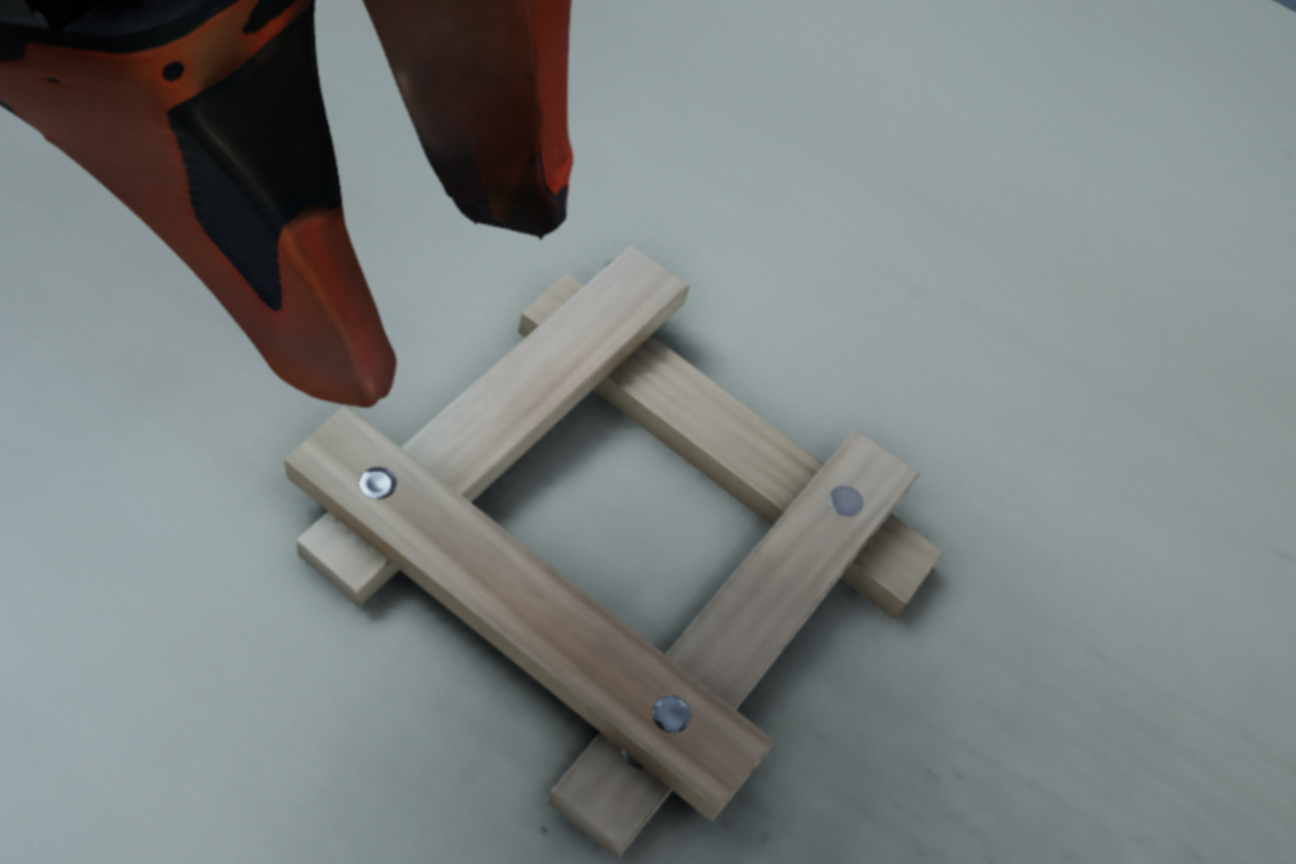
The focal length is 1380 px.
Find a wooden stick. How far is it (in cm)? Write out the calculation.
Location: (573, 656)
Opposite edges: (311, 435), (743, 781)
Size in the image = √((743 − 311)² + (781 − 435)²) = 553 px
Real size ≈ 11.0 cm
Depth = focal length × real size / size in the image = 1380 × 11.0 / 553 = 27.5 cm
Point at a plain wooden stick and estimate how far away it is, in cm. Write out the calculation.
Location: (537, 403)
Opposite edges: (521, 340), (578, 403)
Size in the image = √((578 − 521)² + (403 − 340)²) = 85 px
Real size ≈ 1.9 cm
Depth = focal length × real size / size in the image = 1380 × 1.9 / 85 = 30.8 cm
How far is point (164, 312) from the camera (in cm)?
31.1
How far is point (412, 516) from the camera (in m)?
0.274
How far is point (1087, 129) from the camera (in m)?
0.406
